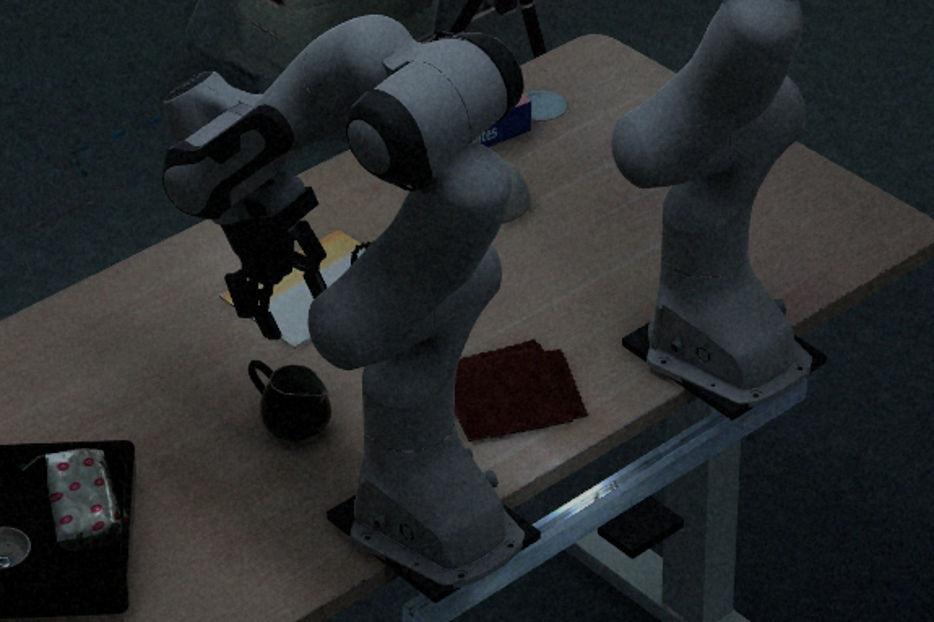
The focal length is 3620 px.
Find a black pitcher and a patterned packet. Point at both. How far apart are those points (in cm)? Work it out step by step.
Black pitcher: at (299, 410), depth ≈ 453.7 cm
Patterned packet: at (75, 517), depth ≈ 439.4 cm
Offset across the image ≈ 29.5 cm
Depth offset = 453.7 − 439.4 = 14.3 cm
Total distance = √(offset across the image² + depth offset²) = √(29.5² + 14.3²) = 32.8 cm
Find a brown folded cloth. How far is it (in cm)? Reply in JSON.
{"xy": [499, 379], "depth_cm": 464.9}
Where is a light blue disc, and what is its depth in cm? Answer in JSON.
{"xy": [548, 106], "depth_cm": 513.3}
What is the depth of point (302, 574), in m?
4.375
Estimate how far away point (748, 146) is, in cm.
447.2
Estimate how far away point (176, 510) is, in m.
4.471
